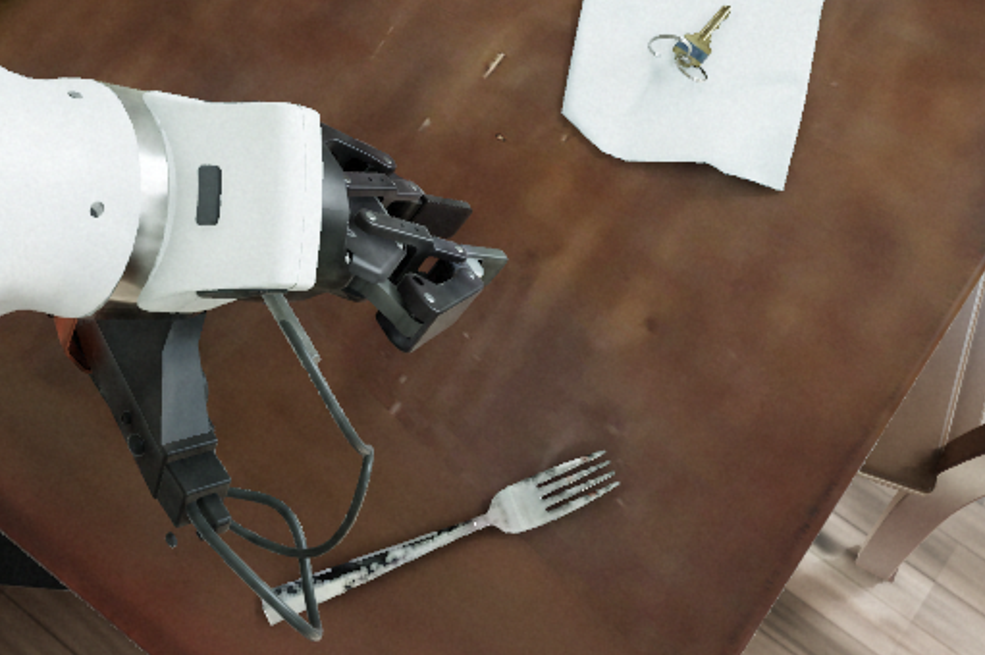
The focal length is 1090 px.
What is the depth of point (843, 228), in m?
0.634
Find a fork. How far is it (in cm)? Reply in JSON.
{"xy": [525, 511], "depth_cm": 59.2}
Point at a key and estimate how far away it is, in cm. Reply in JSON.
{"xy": [691, 47], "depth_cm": 65.2}
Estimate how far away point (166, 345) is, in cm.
44.4
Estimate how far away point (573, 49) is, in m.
0.673
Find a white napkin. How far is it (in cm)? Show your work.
Pixel: (773, 0)
Endpoints: (578, 24), (809, 70)
Size in the image = sqrt((809 - 578)^2 + (70 - 24)^2) = 236 px
Physical size: about 14.3 cm
Distance from the camera = focal length * physical size / size in the image = 1090 * 14.3 / 236 = 66.0 cm
